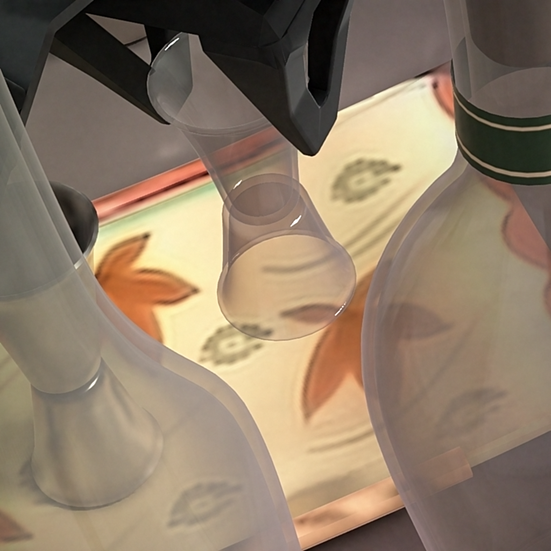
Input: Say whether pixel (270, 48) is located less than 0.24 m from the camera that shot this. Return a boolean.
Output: False
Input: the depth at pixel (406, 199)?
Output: 0.602 m.
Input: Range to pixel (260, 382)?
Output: 0.571 m.
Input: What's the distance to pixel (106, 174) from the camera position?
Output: 0.656 m.
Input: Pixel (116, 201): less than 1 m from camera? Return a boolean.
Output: True
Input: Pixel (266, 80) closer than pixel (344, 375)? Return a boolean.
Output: True
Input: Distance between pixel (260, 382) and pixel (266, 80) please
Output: 0.150 m.
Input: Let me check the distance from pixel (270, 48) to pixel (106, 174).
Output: 0.239 m.
